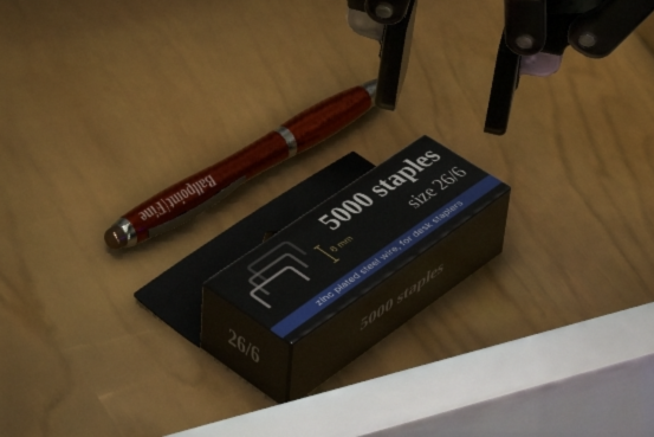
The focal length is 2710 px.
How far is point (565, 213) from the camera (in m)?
0.960
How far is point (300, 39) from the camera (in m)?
1.021
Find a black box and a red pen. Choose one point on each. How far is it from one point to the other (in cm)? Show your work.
Black box: pixel (316, 271), depth ~ 88.0 cm
Red pen: pixel (238, 165), depth ~ 94.7 cm
Difference across the image ~ 4.6 cm
Depth difference = 94.7 - 88.0 = 6.7 cm
Total distance = sqrt(difference across the image**2 + depth difference**2) = sqrt(4.6**2 + 6.7**2) = 8.1 cm
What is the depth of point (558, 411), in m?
0.760
